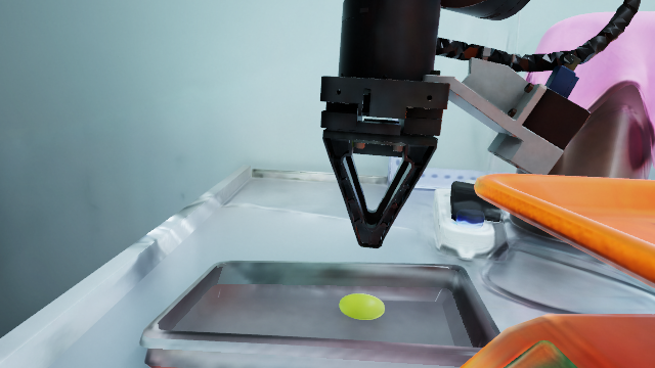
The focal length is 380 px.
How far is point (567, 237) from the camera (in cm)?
9.1
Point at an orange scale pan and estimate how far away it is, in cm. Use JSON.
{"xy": [578, 202], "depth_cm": 14.4}
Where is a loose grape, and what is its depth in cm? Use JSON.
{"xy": [368, 306], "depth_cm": 25.8}
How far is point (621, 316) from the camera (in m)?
0.13
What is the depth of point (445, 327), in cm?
26.1
